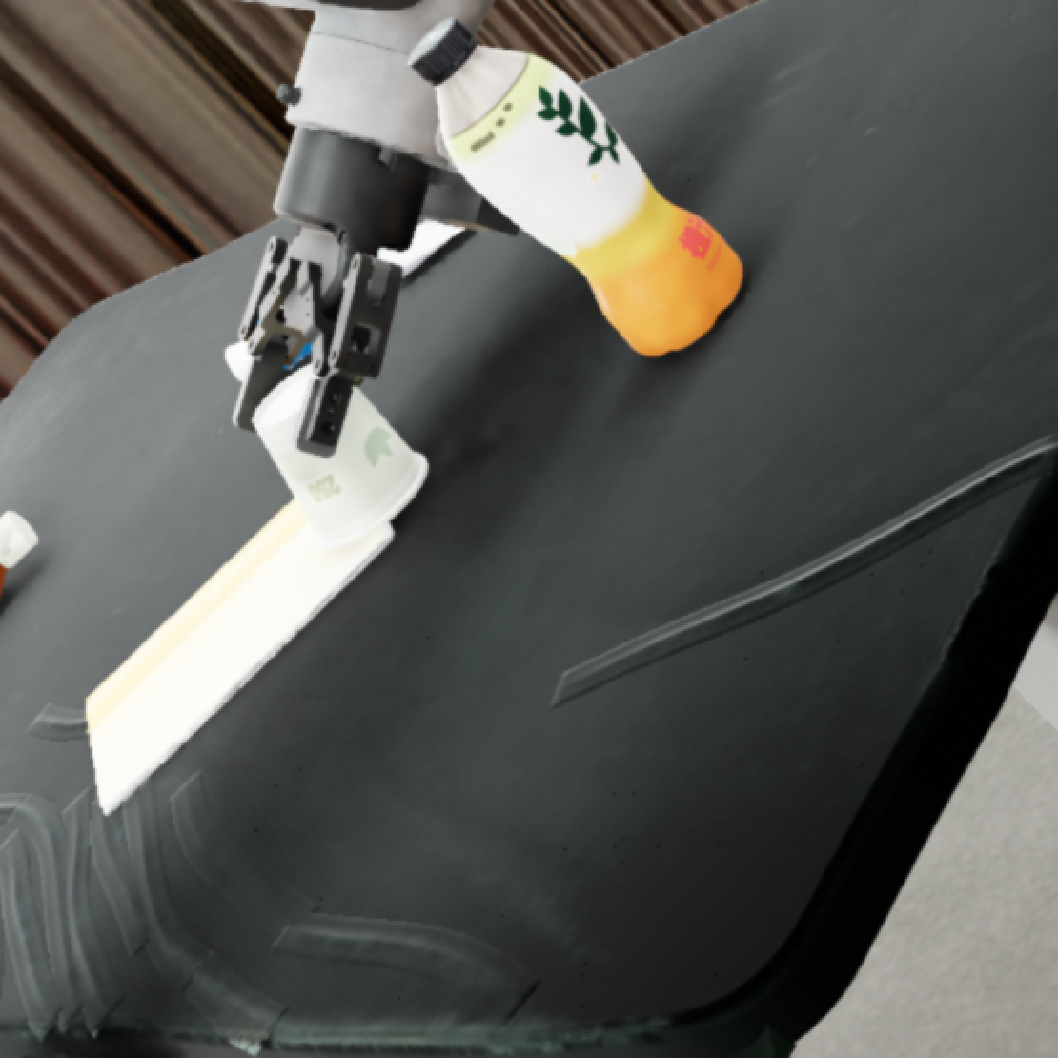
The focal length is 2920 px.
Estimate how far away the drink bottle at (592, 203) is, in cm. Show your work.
Actual size: about 17.1 cm
Edges: (459, 69), (712, 325)
Size in the image = sqrt((712 - 459)^2 + (325 - 69)^2) = 360 px
Depth = focal length * actual size / size in the image = 2920 * 17.1 / 360 = 138.7 cm
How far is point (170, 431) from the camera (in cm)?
195.6
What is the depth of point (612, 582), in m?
1.27
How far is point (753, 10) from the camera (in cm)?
168.0
